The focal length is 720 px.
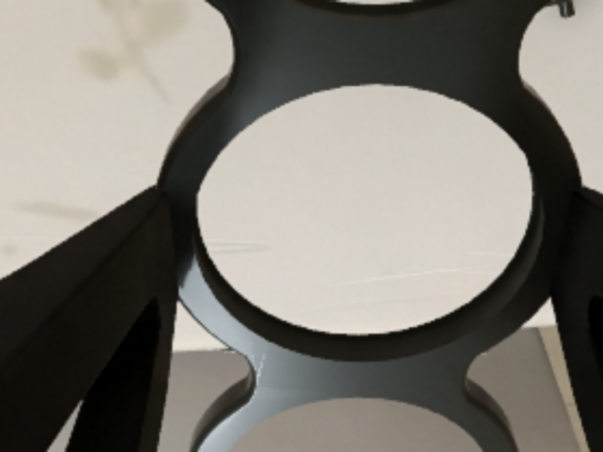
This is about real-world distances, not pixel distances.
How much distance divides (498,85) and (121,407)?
5.5 cm

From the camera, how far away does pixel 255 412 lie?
0.115 metres

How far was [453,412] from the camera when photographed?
0.376 ft

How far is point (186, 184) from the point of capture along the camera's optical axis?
8.9 cm

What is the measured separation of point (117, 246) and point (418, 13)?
0.041 metres

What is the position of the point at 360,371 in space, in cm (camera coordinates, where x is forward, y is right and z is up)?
(10.9, 0.9, -2.1)

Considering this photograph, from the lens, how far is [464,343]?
0.106 metres

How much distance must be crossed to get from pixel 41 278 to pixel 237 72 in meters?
0.032

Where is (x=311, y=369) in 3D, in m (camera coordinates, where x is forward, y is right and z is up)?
(0.109, 0.001, -0.020)

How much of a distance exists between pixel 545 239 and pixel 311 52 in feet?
0.132

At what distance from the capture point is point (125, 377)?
3.30 inches

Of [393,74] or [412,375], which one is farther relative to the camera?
[412,375]

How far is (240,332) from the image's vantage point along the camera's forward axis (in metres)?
0.104

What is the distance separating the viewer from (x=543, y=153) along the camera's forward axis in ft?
0.282

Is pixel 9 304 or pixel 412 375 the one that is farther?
pixel 412 375

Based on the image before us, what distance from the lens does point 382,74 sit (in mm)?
79

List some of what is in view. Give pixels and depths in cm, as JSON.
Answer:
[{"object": "ring strip", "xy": [309, 50], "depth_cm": 7.8}]

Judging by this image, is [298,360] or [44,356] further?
[298,360]
